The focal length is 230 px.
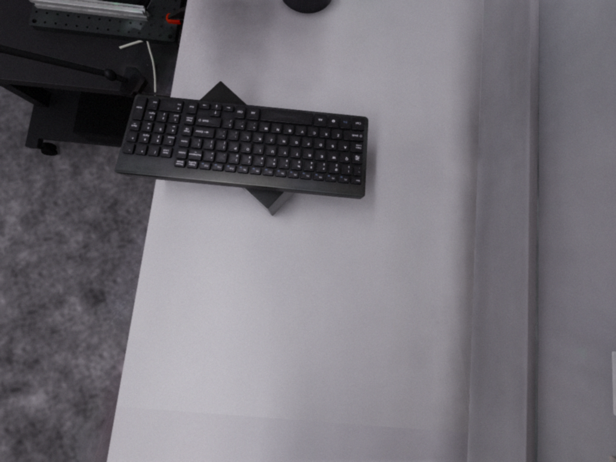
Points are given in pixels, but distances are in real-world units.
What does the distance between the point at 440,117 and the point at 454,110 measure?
34 mm

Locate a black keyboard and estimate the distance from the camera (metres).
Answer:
(145, 151), 0.335 metres

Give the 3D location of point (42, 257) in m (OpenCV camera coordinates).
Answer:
(-1.416, 0.140, 1.215)

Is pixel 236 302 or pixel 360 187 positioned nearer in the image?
pixel 360 187

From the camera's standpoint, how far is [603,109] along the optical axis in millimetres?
283

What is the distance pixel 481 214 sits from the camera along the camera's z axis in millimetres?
436

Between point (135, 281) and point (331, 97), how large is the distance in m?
1.36

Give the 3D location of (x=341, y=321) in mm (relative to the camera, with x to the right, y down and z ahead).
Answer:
(62, 166, 417)

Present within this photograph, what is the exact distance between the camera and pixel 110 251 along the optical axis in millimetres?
1236

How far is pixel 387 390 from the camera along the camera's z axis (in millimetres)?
410

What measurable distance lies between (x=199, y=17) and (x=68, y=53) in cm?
40.1

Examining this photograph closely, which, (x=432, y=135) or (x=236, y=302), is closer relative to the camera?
(x=236, y=302)

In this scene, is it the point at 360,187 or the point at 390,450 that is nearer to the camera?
the point at 360,187

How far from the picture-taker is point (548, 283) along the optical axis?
0.32 metres

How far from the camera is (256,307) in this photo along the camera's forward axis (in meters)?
0.41

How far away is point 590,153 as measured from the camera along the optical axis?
11.47 inches

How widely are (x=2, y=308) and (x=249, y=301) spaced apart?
169.0 cm

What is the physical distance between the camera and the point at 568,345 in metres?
0.29
